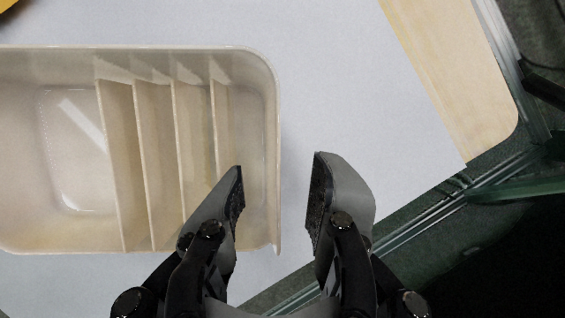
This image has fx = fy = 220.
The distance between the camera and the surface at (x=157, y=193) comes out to sixteen centimetres.
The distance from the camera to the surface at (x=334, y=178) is nine centimetres.
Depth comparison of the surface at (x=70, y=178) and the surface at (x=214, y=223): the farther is the surface at (x=70, y=178).
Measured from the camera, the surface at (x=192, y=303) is six centimetres away.
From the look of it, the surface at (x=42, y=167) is twenty centimetres from the camera.
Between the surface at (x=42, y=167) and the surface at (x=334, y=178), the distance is twenty-seven centimetres.
